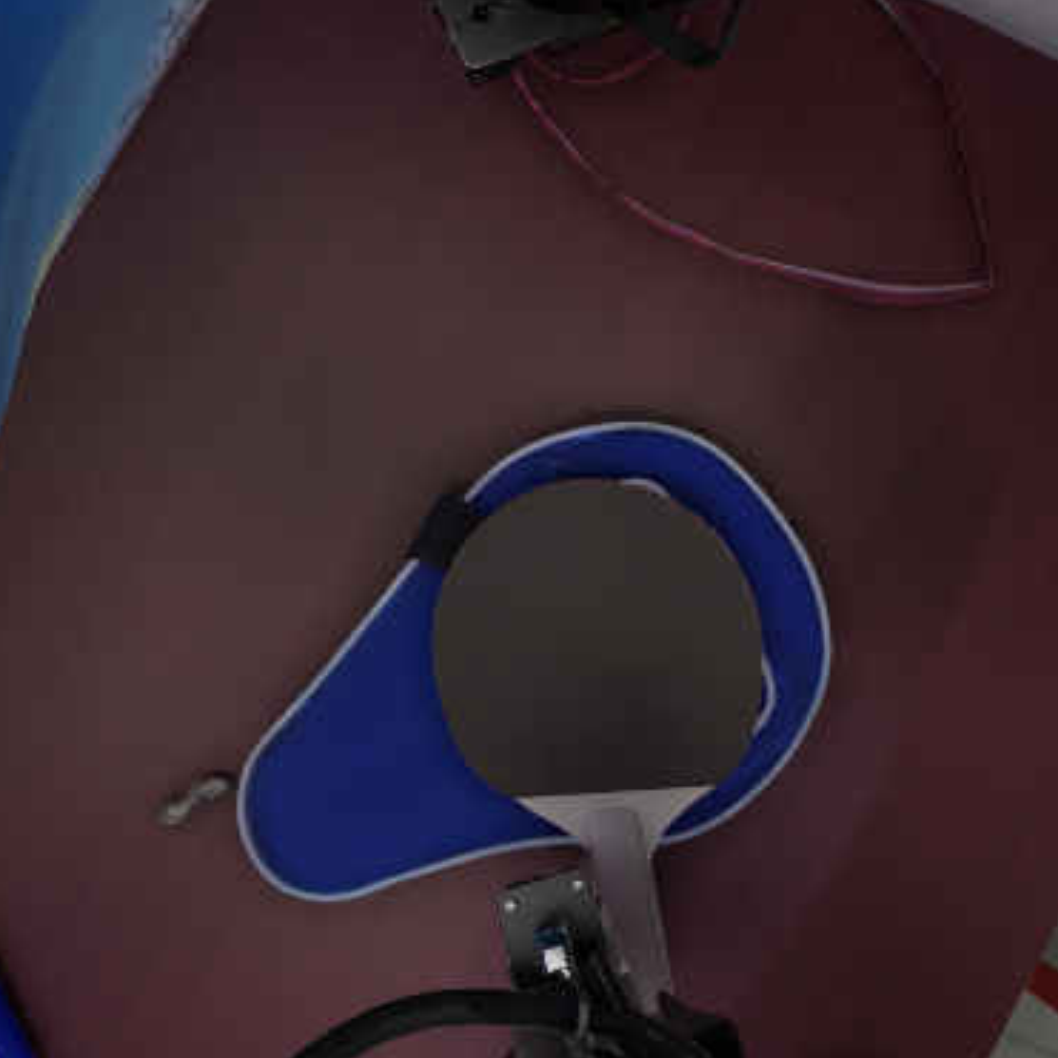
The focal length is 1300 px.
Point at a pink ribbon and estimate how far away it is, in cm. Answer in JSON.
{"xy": [899, 298], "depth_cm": 66.2}
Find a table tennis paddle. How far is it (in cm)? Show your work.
Location: (617, 708)
Edges: (519, 801), (760, 628)
Size in the image = sqrt((760 - 519)^2 + (801 - 628)^2) = 297 px
Physical size ≈ 13.8 cm
Depth = focal length * physical size / size in the image = 1300 * 13.8 / 297 = 60.4 cm
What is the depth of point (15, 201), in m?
0.512
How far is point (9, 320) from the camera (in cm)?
52.0
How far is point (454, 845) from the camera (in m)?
0.612
